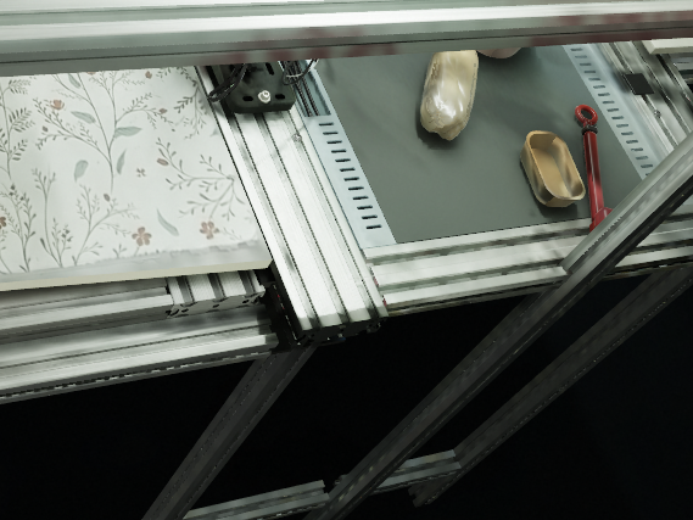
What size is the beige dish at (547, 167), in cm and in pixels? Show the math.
Physical span: about 8.5 cm
Opposite edges: (534, 131), (566, 205)
Span in the image = sqrt((566 - 534)^2 + (205 - 131)^2) = 81 px
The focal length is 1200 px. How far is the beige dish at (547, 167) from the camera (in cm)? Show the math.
Distance = focal length * physical span / span in the image = 1200 * 8.5 / 81 = 125.9 cm
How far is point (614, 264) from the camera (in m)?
1.141
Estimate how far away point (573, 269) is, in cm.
117.0
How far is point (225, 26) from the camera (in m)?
0.664
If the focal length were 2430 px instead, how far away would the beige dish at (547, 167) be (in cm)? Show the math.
Distance = focal length * physical span / span in the image = 2430 * 8.5 / 81 = 255.0 cm
